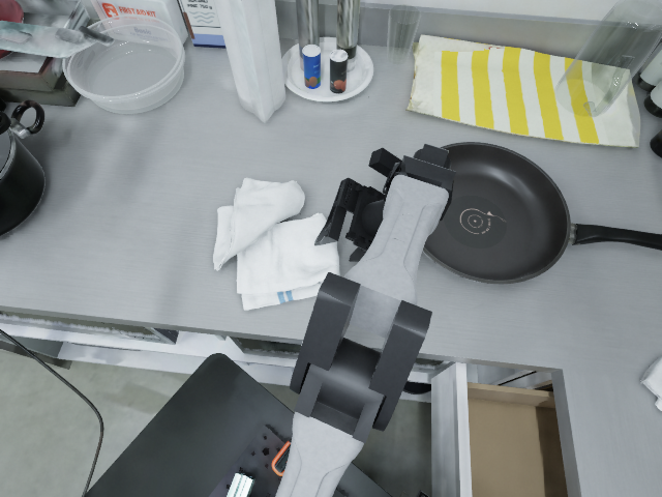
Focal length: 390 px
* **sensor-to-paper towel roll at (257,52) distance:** 75.8 centimeters
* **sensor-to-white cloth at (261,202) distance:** 73.9 centimeters
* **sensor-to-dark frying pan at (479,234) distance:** 77.5 centimeters
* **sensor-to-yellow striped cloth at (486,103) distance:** 93.4 centimeters
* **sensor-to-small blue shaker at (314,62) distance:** 89.0 centimeters
